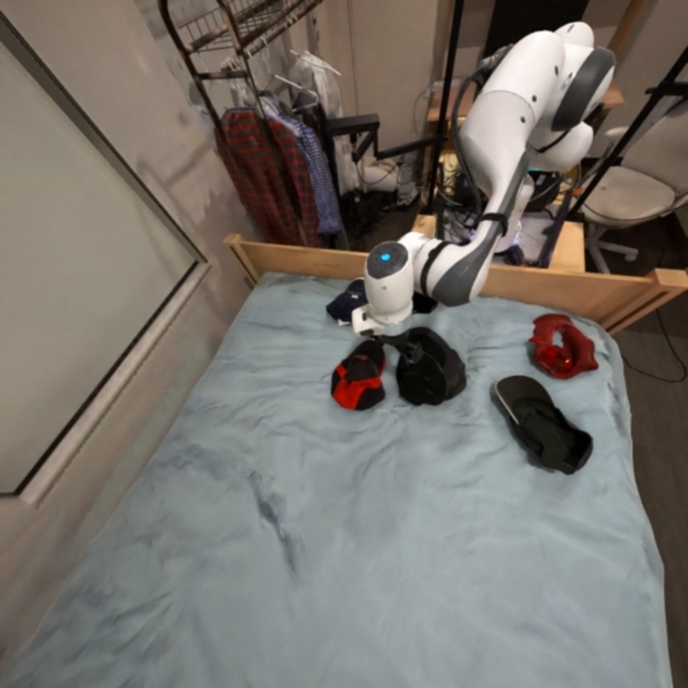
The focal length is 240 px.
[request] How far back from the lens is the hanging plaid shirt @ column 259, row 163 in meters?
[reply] 1.081 meters
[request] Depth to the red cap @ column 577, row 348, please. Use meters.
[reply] 0.750 meters
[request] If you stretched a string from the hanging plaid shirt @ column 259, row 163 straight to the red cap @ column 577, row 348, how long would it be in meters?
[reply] 1.438 meters
